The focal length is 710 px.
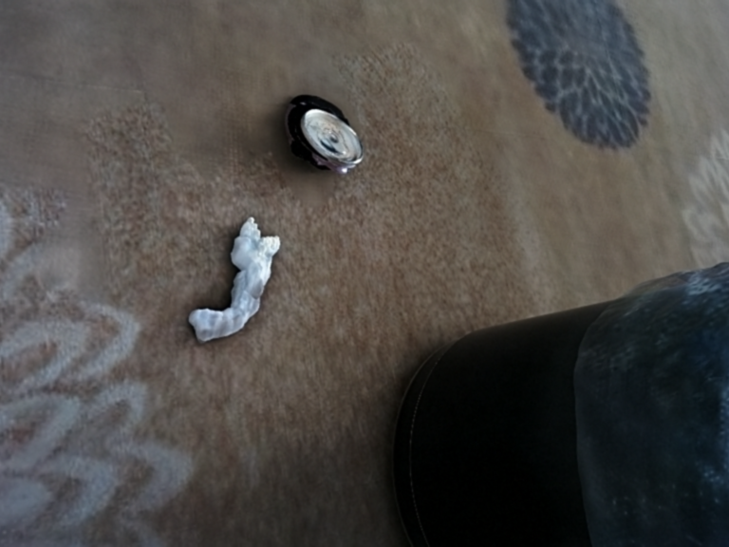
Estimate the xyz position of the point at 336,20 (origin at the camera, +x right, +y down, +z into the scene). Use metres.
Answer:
(-0.025, -0.223, 0.627)

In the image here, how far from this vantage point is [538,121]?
769 millimetres

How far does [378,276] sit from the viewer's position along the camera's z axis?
0.587 metres

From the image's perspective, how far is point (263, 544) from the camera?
473 mm

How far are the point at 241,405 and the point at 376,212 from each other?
20.6 cm

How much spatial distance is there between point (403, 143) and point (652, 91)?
1.490 feet

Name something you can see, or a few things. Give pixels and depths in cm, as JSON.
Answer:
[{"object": "crushed dark can", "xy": [327, 133], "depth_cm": 54.2}, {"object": "crumpled white tissue", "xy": [258, 265], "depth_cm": 49.8}]

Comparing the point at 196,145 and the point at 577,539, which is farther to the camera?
the point at 196,145

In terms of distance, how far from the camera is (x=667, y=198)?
888 mm

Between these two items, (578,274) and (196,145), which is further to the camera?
(578,274)

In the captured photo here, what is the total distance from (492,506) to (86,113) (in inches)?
14.61

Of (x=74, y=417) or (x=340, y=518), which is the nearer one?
(x=74, y=417)

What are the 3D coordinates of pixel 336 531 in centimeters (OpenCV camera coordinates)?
(-2.0, 18.5, 50.9)

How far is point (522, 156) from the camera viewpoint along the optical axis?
0.738 m

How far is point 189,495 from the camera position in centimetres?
45.1

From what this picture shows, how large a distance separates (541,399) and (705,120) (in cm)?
71.6

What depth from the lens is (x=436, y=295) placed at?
62.1 centimetres

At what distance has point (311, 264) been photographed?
0.550 meters
